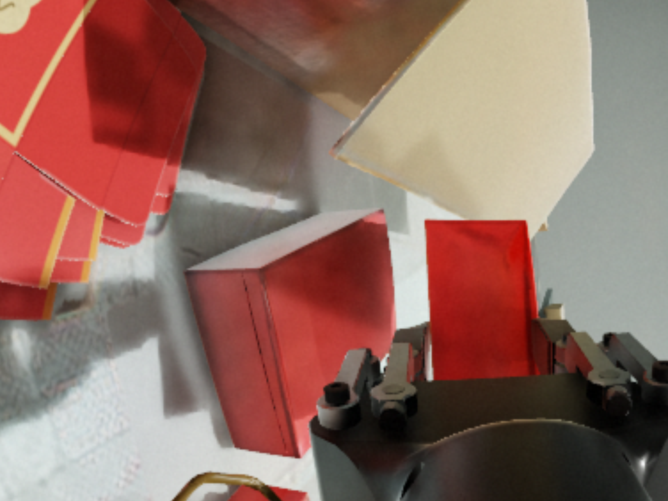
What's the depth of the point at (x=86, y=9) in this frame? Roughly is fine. Roughly 18cm.
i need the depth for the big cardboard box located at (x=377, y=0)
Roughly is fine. Roughly 24cm.
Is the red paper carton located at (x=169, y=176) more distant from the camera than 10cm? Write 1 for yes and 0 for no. 1
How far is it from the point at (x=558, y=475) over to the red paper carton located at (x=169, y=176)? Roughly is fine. Roughly 21cm.
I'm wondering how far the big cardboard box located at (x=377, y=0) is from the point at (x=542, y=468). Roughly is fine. Roughly 23cm.
